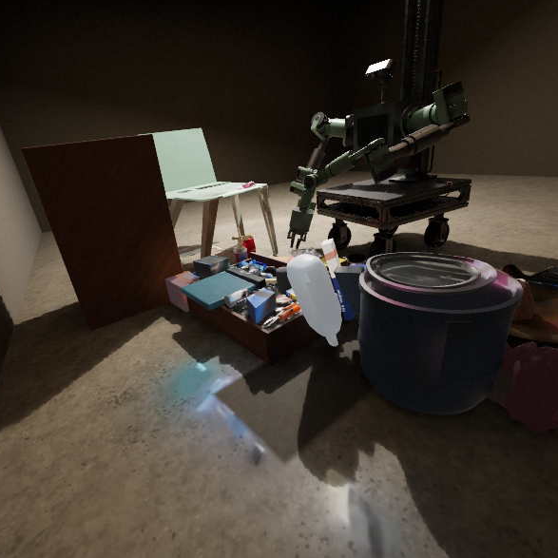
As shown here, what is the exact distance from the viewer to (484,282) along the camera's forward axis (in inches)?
30.98

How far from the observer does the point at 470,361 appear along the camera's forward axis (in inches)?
30.51

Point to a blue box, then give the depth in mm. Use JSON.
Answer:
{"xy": [257, 305], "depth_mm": 1075}

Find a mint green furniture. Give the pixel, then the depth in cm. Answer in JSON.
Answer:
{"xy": [181, 167], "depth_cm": 220.3}

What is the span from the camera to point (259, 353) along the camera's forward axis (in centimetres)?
111.4

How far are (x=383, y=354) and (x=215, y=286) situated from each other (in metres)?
0.729

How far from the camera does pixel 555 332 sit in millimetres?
878

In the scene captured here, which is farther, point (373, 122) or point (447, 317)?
point (373, 122)

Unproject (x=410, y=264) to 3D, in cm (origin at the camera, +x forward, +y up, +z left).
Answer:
(95.8, 3.8, -36.0)

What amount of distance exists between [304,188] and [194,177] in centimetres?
111.1

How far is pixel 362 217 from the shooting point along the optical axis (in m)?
1.684

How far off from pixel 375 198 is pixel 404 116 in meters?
0.360

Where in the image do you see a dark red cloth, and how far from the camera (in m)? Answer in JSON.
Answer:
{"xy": [530, 370], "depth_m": 0.773}

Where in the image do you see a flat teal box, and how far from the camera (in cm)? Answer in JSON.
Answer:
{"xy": [218, 286], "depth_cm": 132.9}

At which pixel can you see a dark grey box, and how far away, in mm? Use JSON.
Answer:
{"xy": [202, 266], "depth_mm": 1470}

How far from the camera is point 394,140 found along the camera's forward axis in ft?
5.305

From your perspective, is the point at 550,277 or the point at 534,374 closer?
the point at 534,374

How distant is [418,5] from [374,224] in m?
1.017

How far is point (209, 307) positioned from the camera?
119.0 cm

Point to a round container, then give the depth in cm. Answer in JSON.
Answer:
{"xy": [389, 272], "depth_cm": 92.1}

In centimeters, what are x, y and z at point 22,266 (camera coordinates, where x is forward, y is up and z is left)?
(205.0, 8.2, 173.6)

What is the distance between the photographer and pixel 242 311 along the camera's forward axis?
1.177 m

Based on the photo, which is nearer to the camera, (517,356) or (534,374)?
(534,374)
